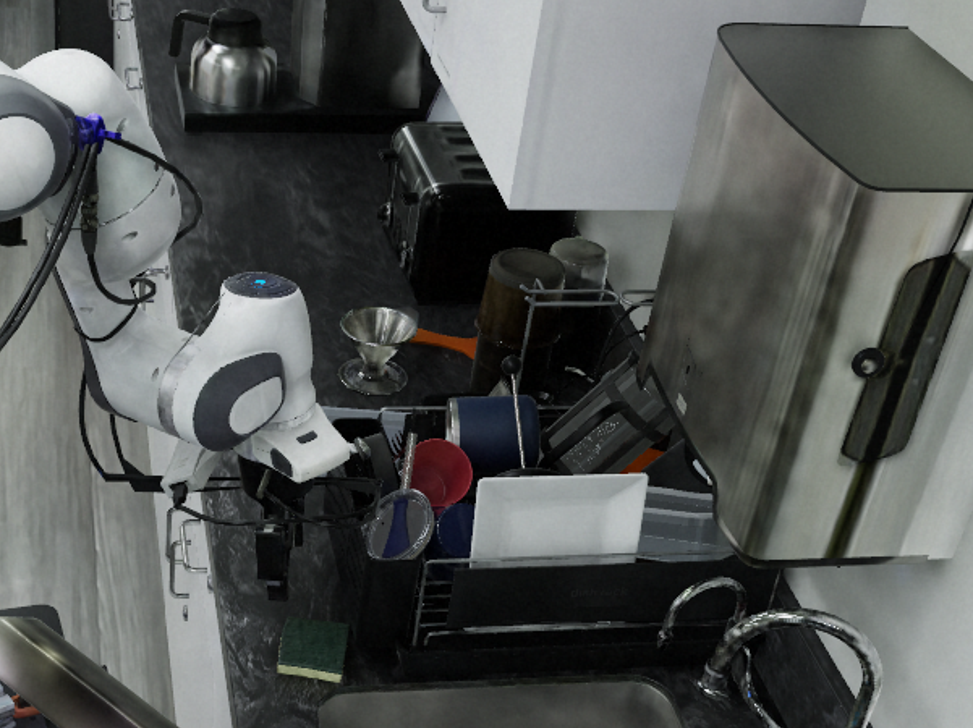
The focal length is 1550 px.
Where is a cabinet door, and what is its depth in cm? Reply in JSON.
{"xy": [484, 13], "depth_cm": 166.2}
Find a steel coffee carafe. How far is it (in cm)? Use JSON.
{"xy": [224, 65], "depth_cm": 275.9}
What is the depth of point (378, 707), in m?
1.718
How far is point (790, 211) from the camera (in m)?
1.244
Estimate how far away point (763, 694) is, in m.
1.716
